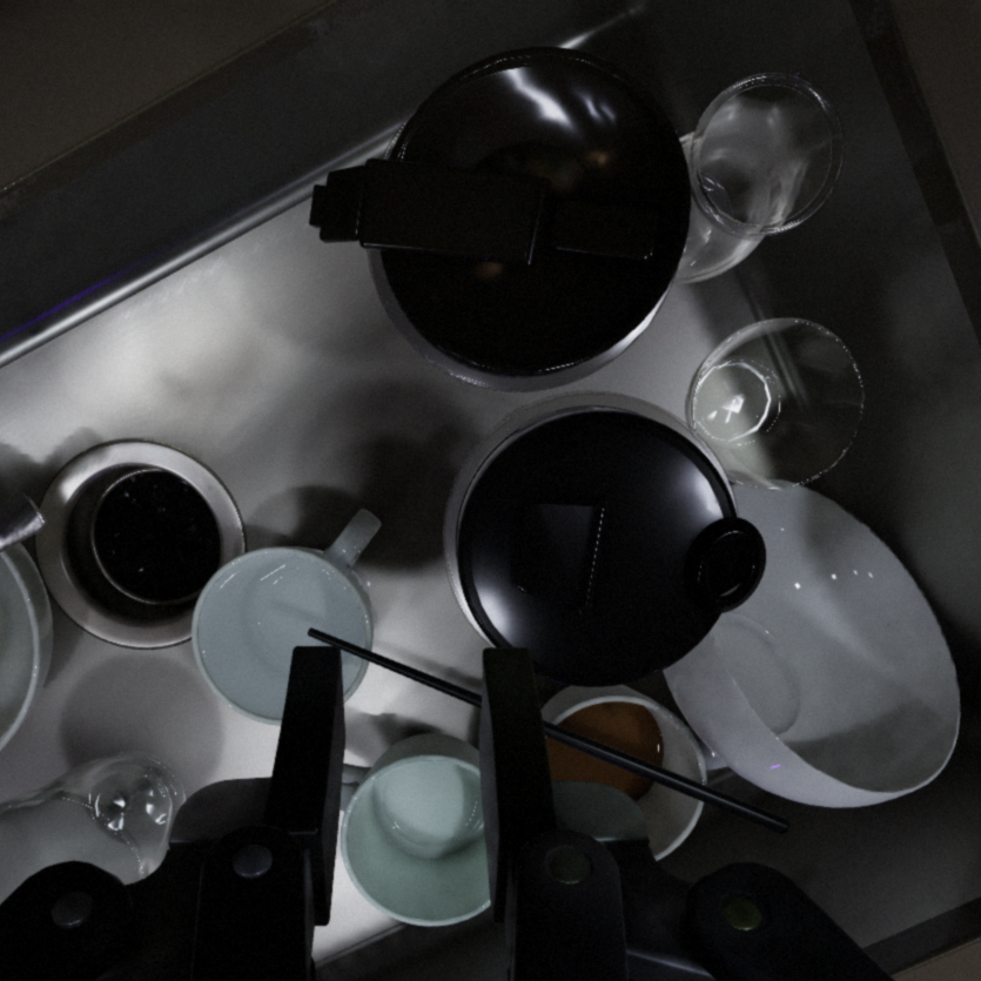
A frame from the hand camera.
**Are the jaws nearer the utensil at (640, 765) or the small glass at (790, 371)?**
The utensil

**does the gripper's pointing line pass within 50 millimetres of the spot at pixel (502, 613)
Yes or no?**
No

**Still short of the spot at pixel (806, 710) after the jaws advance 100 millimetres straight ahead? Yes or no?**
Yes

**How far apart sideways are the gripper tips and the spot at pixel (806, 710), and in what direction? In mm, please.**
199 millimetres to the right

**How far must you still advance to be level with the spot at pixel (502, 613)? In mm, please.**
Approx. 144 millimetres

